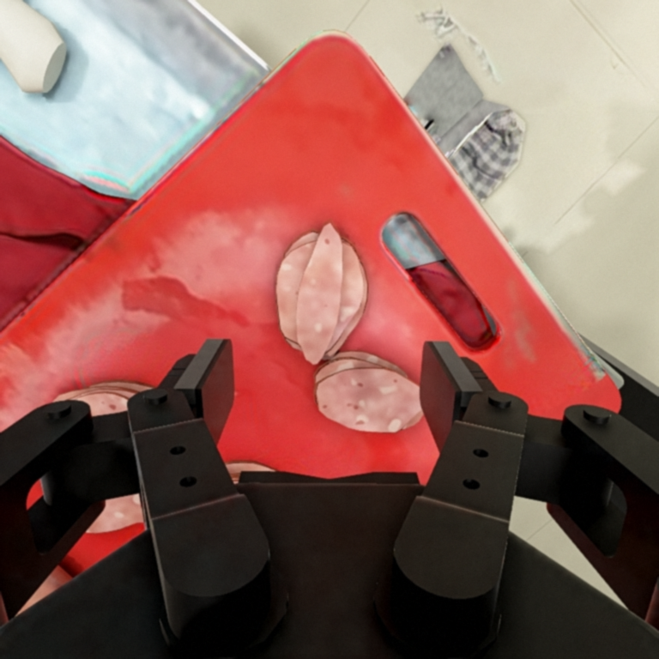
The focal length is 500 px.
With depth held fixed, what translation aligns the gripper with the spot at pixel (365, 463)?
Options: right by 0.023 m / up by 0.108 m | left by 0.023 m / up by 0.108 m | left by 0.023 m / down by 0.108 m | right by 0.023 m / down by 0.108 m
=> right by 0.023 m / down by 0.108 m
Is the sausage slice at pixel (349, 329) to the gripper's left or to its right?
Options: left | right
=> right
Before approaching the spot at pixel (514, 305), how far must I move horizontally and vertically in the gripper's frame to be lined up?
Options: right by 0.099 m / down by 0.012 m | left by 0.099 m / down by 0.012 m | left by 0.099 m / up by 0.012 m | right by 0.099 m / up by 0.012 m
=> right by 0.099 m / down by 0.012 m
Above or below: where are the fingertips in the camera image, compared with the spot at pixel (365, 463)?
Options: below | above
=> above
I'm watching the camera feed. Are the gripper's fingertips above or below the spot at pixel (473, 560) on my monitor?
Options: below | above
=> above
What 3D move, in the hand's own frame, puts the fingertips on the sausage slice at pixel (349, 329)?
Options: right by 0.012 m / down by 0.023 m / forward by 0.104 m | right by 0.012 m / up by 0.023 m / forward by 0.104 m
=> right by 0.012 m / down by 0.023 m / forward by 0.104 m
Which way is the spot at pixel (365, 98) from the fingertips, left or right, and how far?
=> Right by 0.018 m
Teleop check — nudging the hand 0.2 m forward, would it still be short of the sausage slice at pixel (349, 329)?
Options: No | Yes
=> No
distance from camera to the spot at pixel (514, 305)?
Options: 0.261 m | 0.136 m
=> 0.261 m
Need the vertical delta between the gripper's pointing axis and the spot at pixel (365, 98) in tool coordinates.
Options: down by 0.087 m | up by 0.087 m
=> up by 0.087 m
